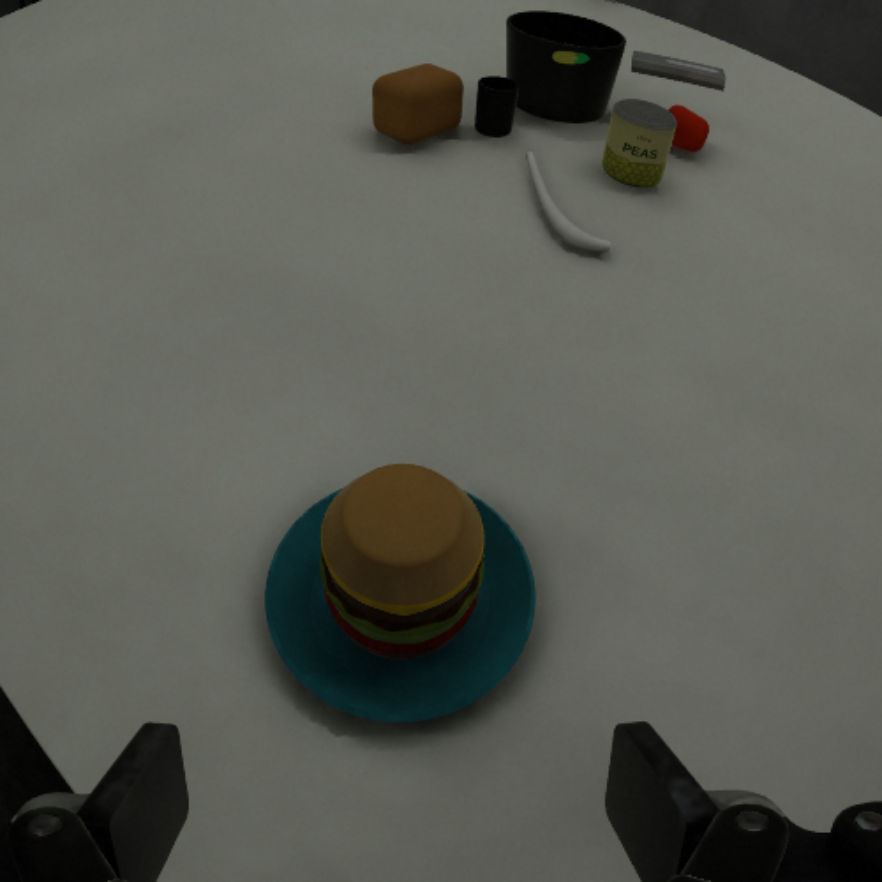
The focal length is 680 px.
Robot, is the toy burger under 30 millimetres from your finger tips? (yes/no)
No.
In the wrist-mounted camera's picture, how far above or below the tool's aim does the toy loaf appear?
285 millimetres up.
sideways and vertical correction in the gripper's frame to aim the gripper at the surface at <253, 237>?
82 millimetres to the left and 174 millimetres up.
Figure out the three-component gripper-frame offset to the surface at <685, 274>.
171 millimetres to the right, 154 millimetres up and 240 millimetres forward.
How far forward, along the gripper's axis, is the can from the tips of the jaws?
Roughly 280 millimetres.
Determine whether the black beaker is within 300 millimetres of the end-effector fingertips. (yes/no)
No.
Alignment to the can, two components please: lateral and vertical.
156 millimetres to the right and 248 millimetres up.
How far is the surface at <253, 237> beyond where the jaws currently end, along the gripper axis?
Roughly 257 millimetres.
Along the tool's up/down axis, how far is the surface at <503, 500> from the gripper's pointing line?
34 millimetres up.
